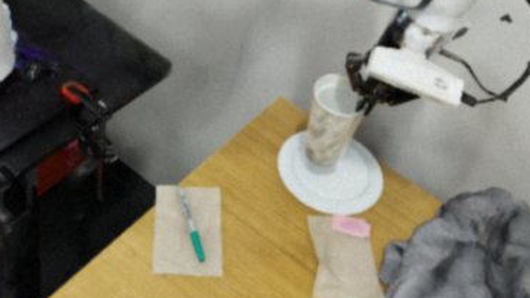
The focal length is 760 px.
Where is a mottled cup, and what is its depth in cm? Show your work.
Position in the image: (327, 129)
Endpoints: (310, 109), (353, 131)
Span in pixels = sqrt((353 - 310)^2 + (131 - 109)^2) = 48 px
Physical span: about 7.6 cm
Distance from the camera = focal length * physical span / span in pixels = 760 * 7.6 / 48 = 120.3 cm
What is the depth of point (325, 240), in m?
1.205
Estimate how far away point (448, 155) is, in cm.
147.3
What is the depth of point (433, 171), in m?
1.514
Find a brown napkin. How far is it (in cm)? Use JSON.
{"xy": [350, 272], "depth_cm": 117.0}
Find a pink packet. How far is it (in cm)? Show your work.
Position in the image: (363, 230)
Endpoints: (333, 221), (369, 231)
Span in pixels = sqrt((369 - 333)^2 + (231 - 221)^2) = 37 px
Physical span: about 6.1 cm
Distance from the camera = focal length * physical span / span in pixels = 760 * 6.1 / 37 = 125.3 cm
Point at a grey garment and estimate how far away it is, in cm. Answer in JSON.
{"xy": [509, 287], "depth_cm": 119.3}
